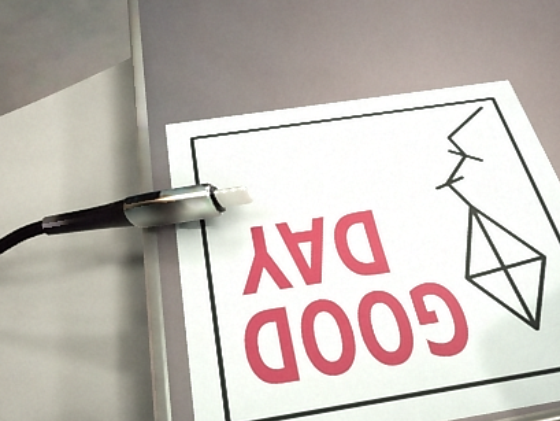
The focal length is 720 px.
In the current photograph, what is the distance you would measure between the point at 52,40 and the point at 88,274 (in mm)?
1287

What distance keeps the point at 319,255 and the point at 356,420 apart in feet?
0.126

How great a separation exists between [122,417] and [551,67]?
142mm

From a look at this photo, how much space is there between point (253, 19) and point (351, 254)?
0.290 feet

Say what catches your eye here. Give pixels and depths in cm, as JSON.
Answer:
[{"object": "charging cable", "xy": [128, 207], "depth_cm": 15.6}]

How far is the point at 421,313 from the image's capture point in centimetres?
14.7

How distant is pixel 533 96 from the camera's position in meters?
0.186

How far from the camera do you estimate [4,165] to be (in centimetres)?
21.0

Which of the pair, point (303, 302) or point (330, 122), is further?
point (330, 122)

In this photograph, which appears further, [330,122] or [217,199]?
[330,122]

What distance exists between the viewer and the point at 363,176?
17.1 cm

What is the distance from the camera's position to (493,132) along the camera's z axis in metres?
0.179

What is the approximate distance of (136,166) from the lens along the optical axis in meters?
0.208

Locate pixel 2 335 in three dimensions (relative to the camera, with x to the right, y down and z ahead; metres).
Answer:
(-0.066, 0.030, 0.174)

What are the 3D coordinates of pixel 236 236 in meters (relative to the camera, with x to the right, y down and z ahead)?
(-0.010, 0.006, 0.161)

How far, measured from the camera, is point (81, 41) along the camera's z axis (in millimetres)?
1365

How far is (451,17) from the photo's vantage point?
20.9 centimetres

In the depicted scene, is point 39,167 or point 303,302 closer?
point 303,302
